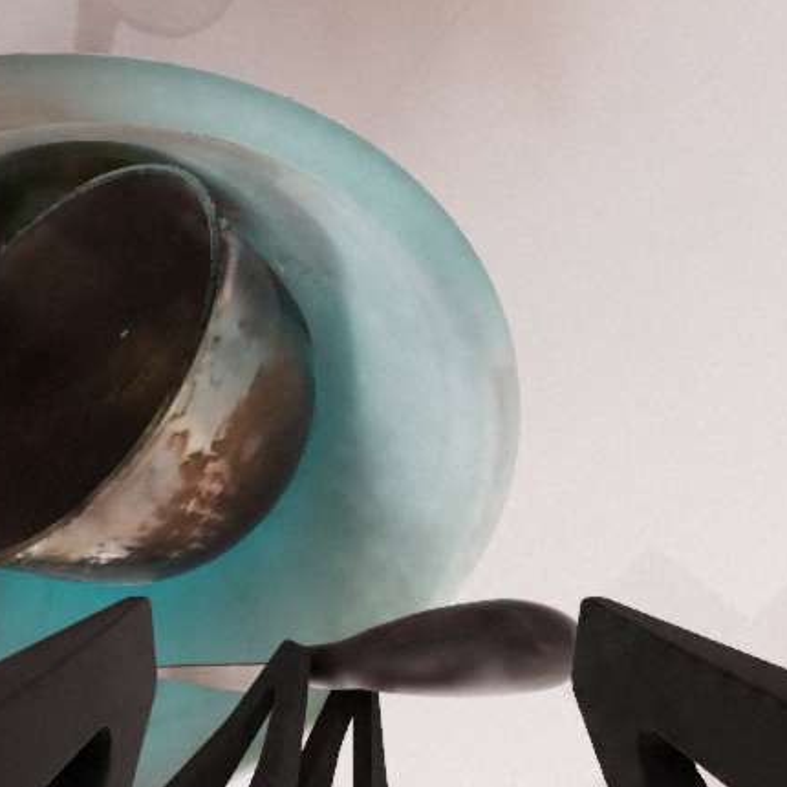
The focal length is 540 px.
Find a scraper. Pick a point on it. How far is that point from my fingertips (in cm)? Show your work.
Where the fingertips would meet: at (364, 638), depth ~ 7.2 cm
Scraper: at (544, 641), depth ~ 12.5 cm
Ahead = object depth - fingertip depth = 12.5 - 7.2 = 5.3 cm
Right of the fingertips ~ 4.5 cm
Down from the fingertips ~ 2.6 cm
Straight-line distance = sqrt(ahead**2 + right**2 + down**2) = sqrt(5.3**2 + 4.5**2 + 2.6**2) = 7.4 cm
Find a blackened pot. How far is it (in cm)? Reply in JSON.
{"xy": [189, 460], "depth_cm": 26.4}
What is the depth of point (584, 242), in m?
0.651
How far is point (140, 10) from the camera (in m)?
0.389
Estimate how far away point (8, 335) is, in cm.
41.3
